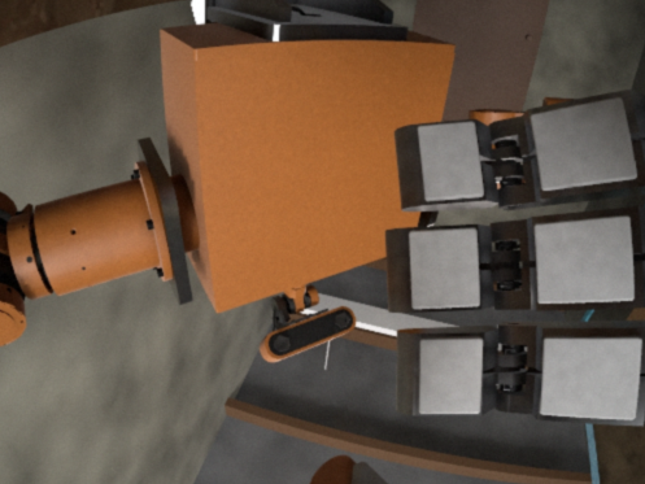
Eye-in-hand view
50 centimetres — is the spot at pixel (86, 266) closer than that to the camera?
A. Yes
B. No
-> A
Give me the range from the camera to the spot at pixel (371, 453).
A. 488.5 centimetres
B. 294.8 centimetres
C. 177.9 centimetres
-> C
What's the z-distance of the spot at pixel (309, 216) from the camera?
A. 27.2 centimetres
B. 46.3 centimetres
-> B
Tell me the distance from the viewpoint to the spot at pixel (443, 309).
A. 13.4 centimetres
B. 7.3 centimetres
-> A
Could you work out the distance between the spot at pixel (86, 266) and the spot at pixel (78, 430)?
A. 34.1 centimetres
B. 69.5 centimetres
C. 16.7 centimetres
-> B
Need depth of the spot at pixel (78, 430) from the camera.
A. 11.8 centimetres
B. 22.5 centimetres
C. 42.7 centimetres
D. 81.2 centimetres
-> D
